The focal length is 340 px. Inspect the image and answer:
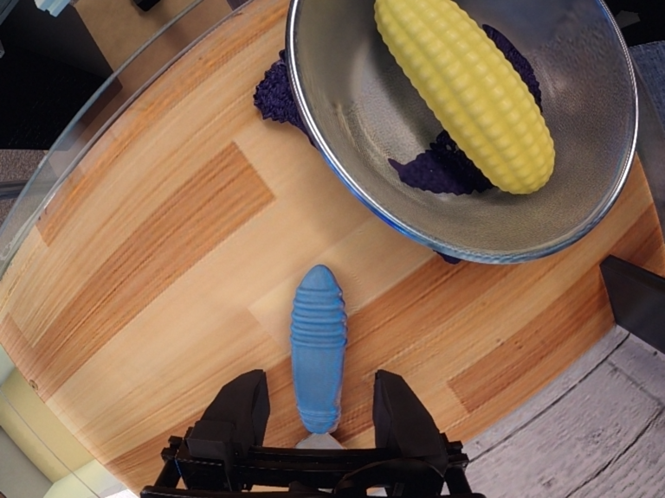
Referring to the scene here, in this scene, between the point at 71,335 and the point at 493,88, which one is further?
the point at 71,335

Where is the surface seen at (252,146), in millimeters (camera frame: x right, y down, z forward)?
(-32, -41, 132)

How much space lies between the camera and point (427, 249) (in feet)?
0.462

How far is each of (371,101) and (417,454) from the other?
0.119 m

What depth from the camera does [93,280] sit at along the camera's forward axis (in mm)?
143

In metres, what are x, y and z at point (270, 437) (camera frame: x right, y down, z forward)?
(-0.033, 0.100, 0.161)

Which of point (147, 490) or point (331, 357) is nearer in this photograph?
point (147, 490)

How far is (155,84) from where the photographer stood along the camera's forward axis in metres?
0.125

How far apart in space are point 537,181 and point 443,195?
0.036 metres

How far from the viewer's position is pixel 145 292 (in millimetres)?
144

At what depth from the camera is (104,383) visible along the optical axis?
155 mm

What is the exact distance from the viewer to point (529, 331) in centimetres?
15.0

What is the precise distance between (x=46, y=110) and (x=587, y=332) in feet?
1.999

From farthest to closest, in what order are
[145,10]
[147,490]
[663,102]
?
[145,10] > [663,102] > [147,490]

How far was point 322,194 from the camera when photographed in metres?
0.136

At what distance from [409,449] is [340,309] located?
0.203 feet

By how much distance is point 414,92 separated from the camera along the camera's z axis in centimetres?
12.0
